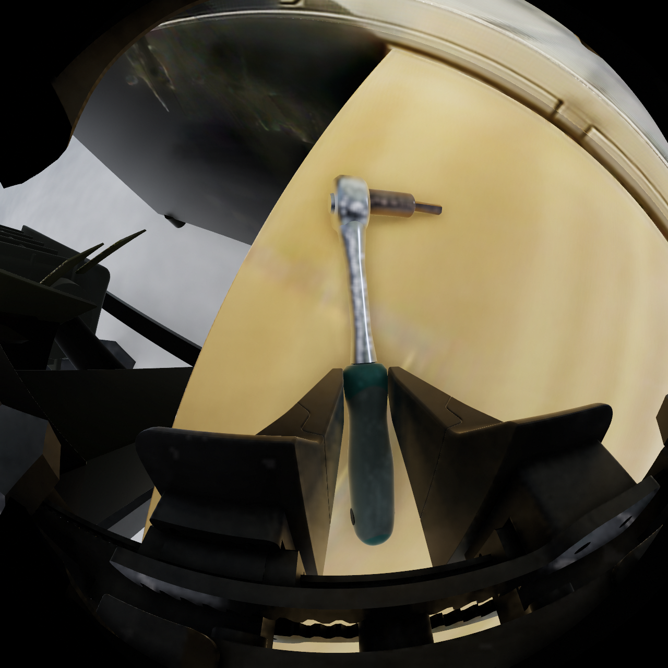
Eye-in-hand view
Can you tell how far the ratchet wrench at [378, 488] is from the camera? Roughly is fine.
The depth is 4 inches.
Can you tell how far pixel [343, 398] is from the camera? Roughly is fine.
The depth is 4 inches.
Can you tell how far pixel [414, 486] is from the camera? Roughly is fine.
The depth is 3 inches.
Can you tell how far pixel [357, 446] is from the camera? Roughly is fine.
The depth is 4 inches.
